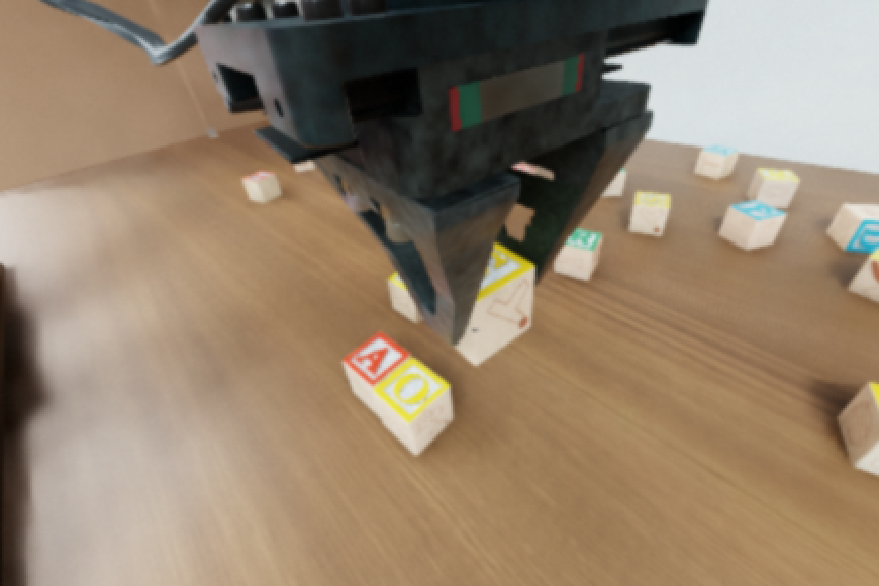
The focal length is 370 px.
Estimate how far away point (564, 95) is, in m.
0.069
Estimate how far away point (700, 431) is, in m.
0.196
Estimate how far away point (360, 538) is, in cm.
16.8
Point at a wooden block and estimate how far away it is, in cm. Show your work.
Pixel: (857, 227)
Edges: (866, 204), (866, 252)
Size in pixels = 252 - 204 = 48 px
Physical size ≈ 4.0 cm
Depth = focal length · physical size / size in pixels = 370 · 4.0 / 48 = 30.8 cm
